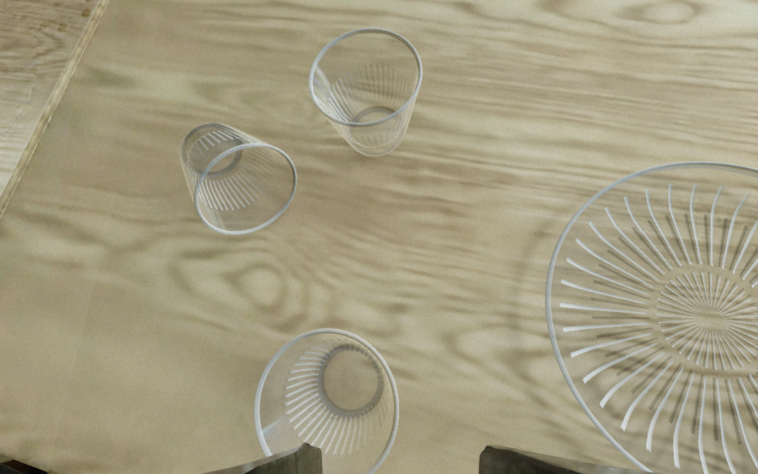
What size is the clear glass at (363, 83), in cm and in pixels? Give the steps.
Real size ~ 9.0 cm
Edge pixels: (345, 139), (382, 28)
Size in the image = sqrt((382 - 345)**2 + (139 - 28)**2) = 117 px
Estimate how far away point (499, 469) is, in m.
0.073
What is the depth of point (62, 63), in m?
0.387
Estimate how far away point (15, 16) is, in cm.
41.8
